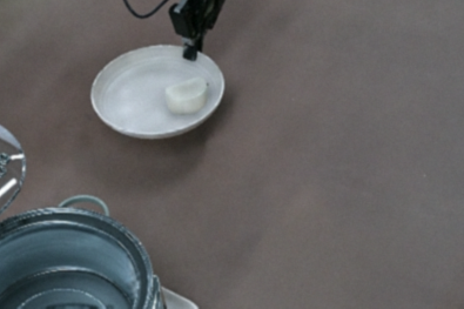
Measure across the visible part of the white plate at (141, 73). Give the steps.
Physical size ~ 19.9 cm
Opposite edges: (91, 103), (224, 80)
Size in the image = sqrt((224 - 91)**2 + (103 - 80)**2) = 135 px
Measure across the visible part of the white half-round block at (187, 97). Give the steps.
Physical size ~ 6.2 cm
Opposite edges: (167, 104), (207, 91)
Size in the image = sqrt((207 - 167)**2 + (104 - 91)**2) = 42 px
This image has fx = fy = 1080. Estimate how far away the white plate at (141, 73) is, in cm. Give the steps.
Distance = focal length * physical size / size in the image = 1080 * 19.9 / 135 = 159.2 cm
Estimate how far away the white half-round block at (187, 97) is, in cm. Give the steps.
Distance = focal length * physical size / size in the image = 1080 * 6.2 / 42 = 159.4 cm
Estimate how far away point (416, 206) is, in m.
1.452
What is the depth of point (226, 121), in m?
1.634
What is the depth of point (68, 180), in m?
1.578
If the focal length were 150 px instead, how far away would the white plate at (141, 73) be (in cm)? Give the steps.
Distance = focal length * physical size / size in the image = 150 * 19.9 / 135 = 22.1 cm
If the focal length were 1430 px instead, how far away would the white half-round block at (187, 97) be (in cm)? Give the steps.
Distance = focal length * physical size / size in the image = 1430 * 6.2 / 42 = 211.1 cm
